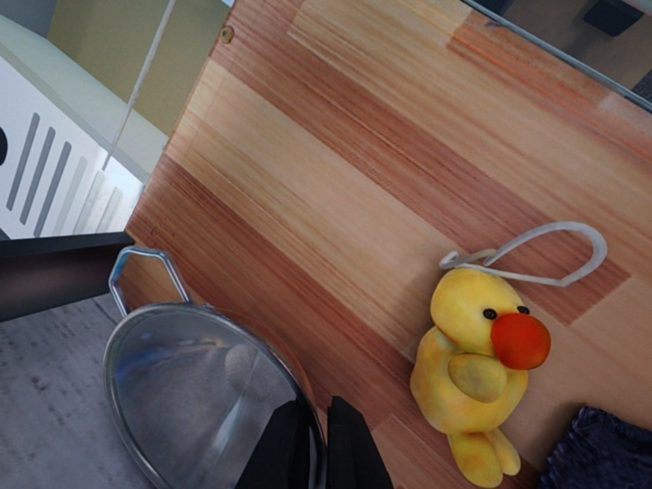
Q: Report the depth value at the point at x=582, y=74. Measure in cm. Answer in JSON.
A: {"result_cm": 8.3}
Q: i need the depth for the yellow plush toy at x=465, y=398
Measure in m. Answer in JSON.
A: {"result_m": 0.078}
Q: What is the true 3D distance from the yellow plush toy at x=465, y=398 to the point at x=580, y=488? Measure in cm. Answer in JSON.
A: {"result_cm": 6.5}
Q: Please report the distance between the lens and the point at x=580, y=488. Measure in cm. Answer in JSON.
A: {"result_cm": 8.5}
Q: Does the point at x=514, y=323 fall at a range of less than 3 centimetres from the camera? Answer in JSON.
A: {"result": false}
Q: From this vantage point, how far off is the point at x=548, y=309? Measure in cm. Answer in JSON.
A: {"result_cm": 9.4}
